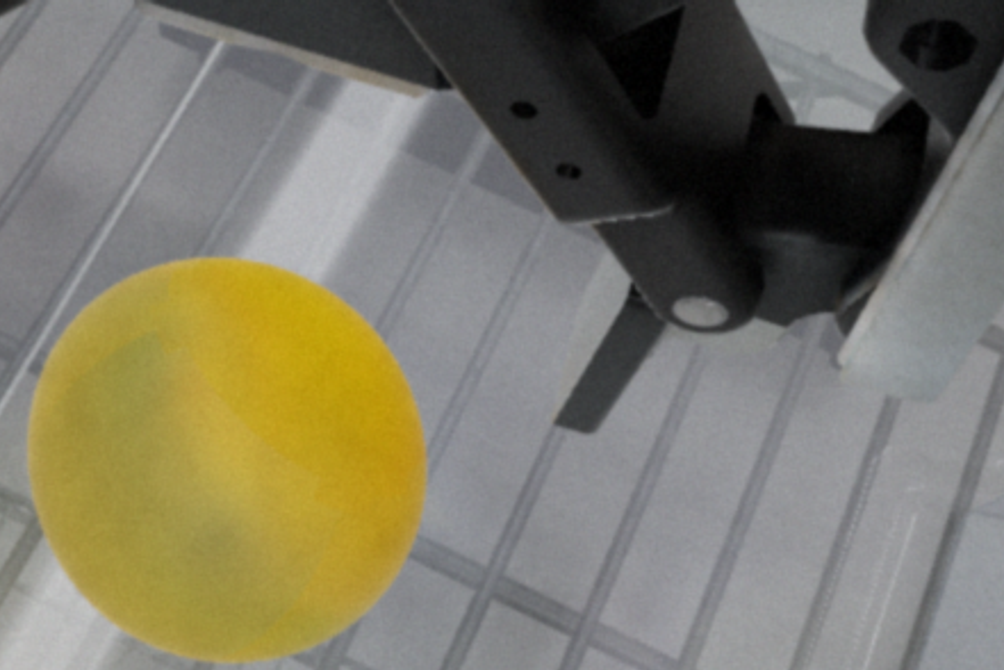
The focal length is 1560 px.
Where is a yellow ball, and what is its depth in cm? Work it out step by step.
Location: (247, 484)
Edges: (226, 258), (226, 663)
Apparent size = 663 − 258 = 405 px
Real size ≈ 6.4 cm
Distance from the camera = focal length × real size / apparent size = 1560 × 6.4 / 405 = 24.7 cm
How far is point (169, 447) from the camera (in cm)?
22.7
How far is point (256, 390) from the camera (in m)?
0.230
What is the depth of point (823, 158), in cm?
16.6
